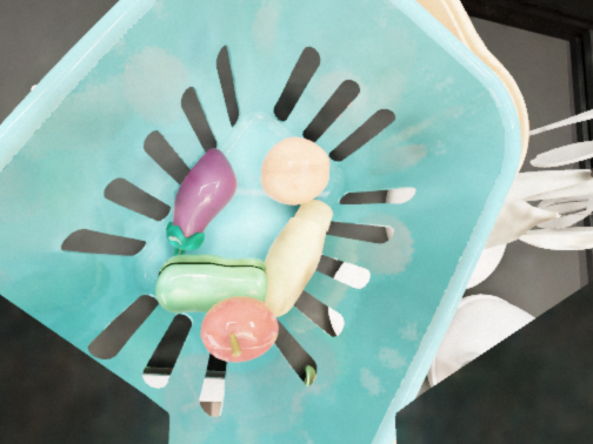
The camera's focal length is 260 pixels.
How far the fingers are from the round toy food @ <290, 166>?
=> 14.7 centimeters
Is the purple toy eggplant less than 6 centimeters from where the fingers end?
=> no
The elongated toy food @ <297, 242>: lateral and vertical shift needed to align the TCP?
=> 1.2 centimeters to the right, 4.8 centimeters up
How far back from the lens is the elongated toy food @ <297, 242>?
=> 18.7 centimeters
how much do we shift the wrist sideways to center the fingers on the spot at pixel <395, 392>
=> 4.7 centimeters to the right
Tell me how much farther the gripper must advance to line up with the spot at pixel <395, 392>.
=> 4.3 centimeters
